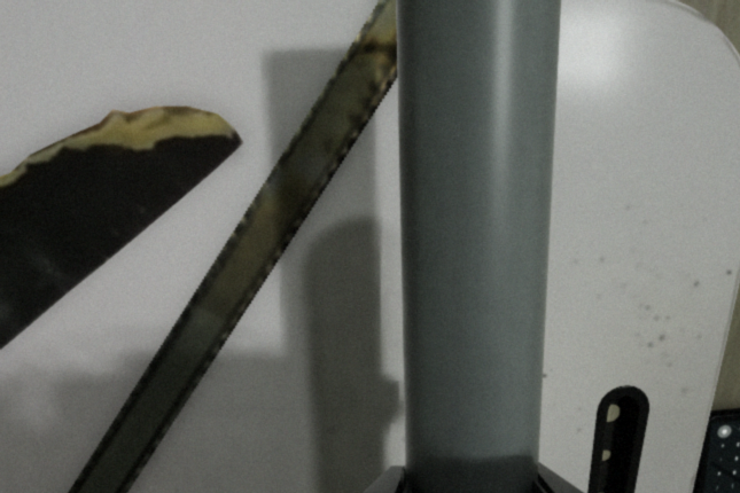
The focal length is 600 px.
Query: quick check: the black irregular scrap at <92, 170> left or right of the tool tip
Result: I'd say left.
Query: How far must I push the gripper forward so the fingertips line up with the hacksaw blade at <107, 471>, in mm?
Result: I'd say 60 millimeters.
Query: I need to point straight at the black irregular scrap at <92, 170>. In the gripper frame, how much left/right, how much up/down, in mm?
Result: To line the gripper up with the black irregular scrap at <92, 170> in its own frame, it should move 124 millimeters left and 81 millimeters up.
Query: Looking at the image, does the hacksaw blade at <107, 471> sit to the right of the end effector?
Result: no
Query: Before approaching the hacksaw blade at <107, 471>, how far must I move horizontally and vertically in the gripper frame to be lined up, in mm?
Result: The gripper should go 136 millimeters left and 34 millimeters down.
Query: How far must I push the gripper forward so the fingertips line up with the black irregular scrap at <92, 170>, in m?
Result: About 0.062 meters along the axis.
